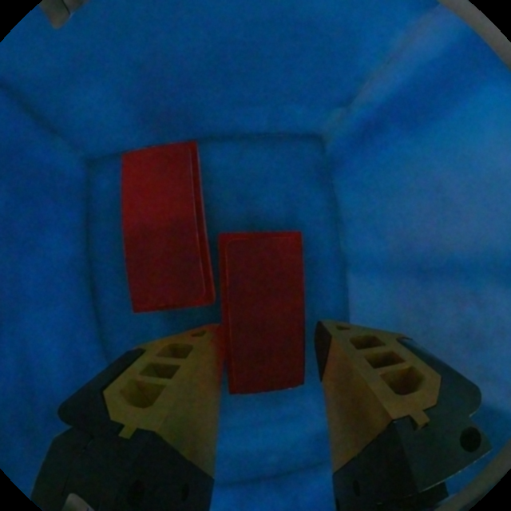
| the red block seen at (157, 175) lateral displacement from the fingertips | 4.1 cm left |
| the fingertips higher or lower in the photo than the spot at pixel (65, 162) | lower |
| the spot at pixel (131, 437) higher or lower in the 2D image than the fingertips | lower |
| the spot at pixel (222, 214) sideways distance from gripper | 2.1 cm left |
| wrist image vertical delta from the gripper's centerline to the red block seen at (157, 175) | 6.5 cm up |
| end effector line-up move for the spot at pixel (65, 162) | 8.9 cm left, then 7.8 cm up |
